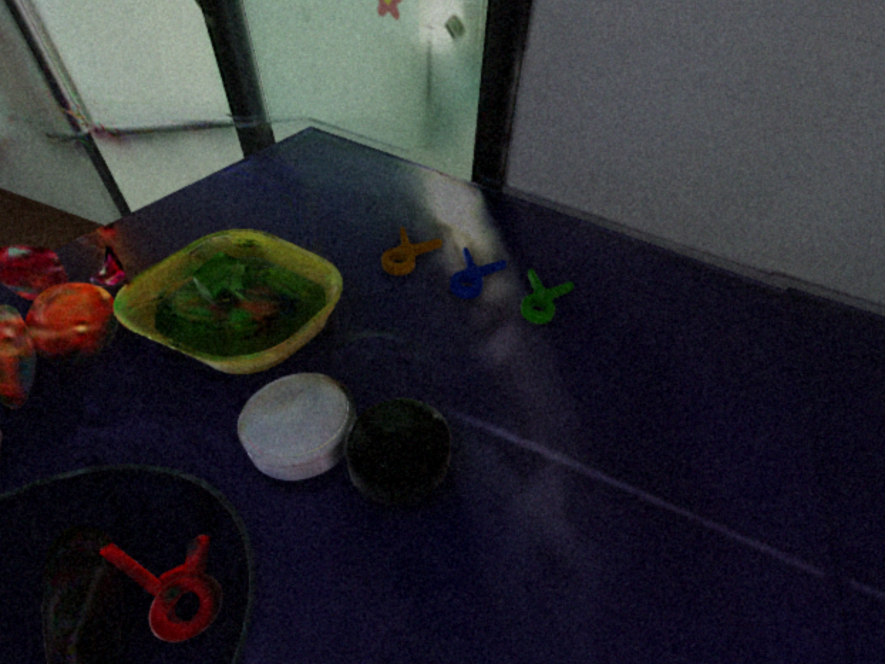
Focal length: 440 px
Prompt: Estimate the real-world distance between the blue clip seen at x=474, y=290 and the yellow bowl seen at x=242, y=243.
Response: 411 mm

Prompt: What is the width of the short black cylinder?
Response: 132 mm

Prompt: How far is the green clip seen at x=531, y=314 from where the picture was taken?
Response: 832 mm

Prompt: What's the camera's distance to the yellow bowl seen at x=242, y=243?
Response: 762 mm

